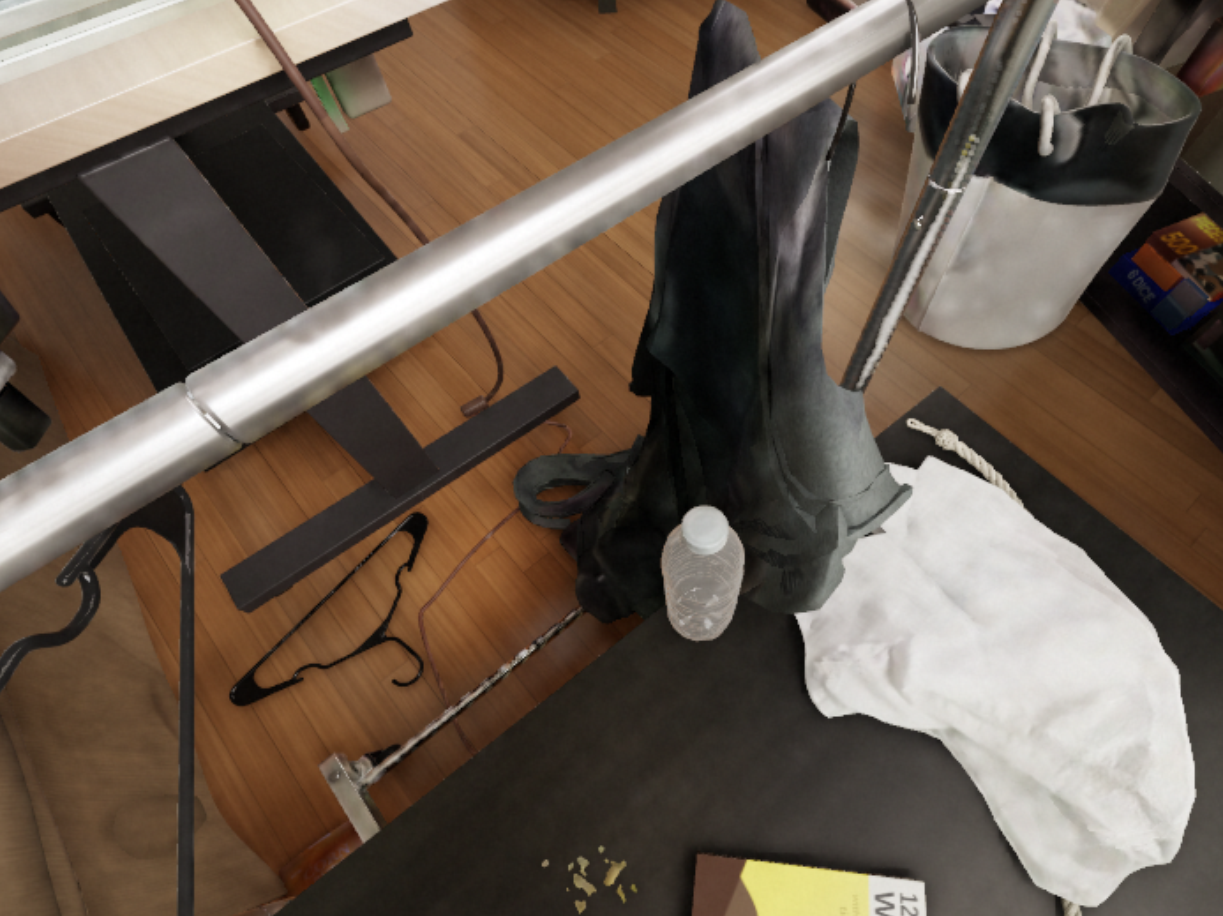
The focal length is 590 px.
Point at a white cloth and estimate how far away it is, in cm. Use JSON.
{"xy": [1061, 698], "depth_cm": 45.3}
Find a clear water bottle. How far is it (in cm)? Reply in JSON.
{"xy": [715, 590], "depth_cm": 40.2}
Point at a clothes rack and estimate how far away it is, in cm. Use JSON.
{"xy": [22, 532], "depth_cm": 13.7}
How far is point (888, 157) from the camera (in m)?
1.475
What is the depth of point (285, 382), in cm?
15.4
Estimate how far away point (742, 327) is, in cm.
45.3
